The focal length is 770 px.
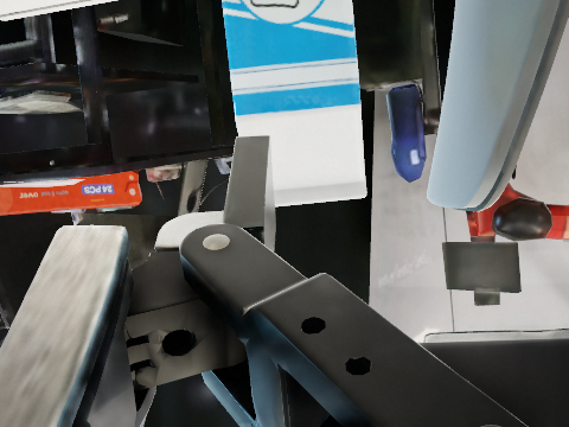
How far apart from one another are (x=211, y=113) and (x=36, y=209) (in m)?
0.67

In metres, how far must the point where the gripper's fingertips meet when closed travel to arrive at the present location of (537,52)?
0.69

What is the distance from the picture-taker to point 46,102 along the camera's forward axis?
1.37m

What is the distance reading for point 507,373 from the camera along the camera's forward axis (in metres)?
0.10

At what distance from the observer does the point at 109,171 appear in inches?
49.54

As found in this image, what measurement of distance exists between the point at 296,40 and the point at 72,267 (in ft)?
0.45

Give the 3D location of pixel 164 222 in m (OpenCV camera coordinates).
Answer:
(-0.281, 0.021, 1.808)

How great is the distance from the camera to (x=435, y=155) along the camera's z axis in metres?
1.04

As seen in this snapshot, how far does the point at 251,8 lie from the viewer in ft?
0.75

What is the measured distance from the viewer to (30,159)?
1369mm

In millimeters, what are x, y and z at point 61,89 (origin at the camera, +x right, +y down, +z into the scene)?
(-478, -265, 1658)

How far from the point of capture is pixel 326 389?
89 millimetres

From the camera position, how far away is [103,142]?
4.376ft

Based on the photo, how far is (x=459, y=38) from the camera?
0.98 metres

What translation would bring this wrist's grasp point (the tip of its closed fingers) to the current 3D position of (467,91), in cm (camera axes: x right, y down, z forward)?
(18.4, -13.0, 75.5)

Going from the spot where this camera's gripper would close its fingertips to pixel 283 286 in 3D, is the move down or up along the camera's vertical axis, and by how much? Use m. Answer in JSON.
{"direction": "down", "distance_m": 0.026}

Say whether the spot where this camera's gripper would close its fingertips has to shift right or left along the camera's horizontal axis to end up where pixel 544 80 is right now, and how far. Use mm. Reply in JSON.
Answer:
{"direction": "right", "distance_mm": 236}

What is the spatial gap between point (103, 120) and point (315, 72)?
1.16 meters

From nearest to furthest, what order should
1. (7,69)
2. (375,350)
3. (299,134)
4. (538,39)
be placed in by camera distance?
1. (375,350)
2. (299,134)
3. (538,39)
4. (7,69)

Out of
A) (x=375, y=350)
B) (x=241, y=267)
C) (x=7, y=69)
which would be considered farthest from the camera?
(x=7, y=69)

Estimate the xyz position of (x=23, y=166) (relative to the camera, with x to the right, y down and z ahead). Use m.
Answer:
(-0.464, -0.083, 1.376)

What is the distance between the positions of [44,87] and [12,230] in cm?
45.0

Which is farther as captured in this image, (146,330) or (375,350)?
(146,330)

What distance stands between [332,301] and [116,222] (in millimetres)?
1582

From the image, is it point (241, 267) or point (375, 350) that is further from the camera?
point (241, 267)
